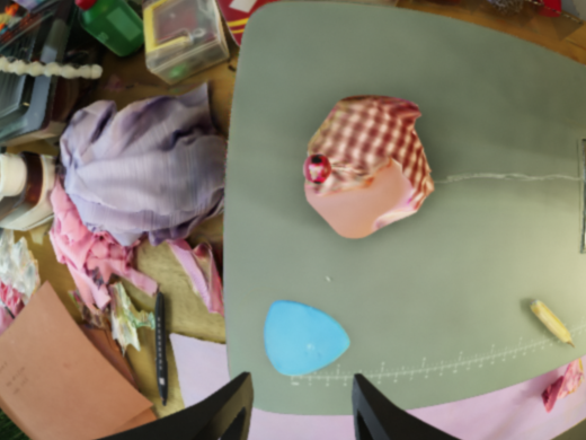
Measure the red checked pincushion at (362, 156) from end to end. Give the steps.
Physical span ≈ 6.4 cm
Edge pixels: (352, 96), (376, 229)
Span in pixels = √((376 - 352)² + (229 - 96)²) = 135 px
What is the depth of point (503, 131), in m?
0.146
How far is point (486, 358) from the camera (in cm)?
13.6
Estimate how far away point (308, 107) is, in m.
0.144
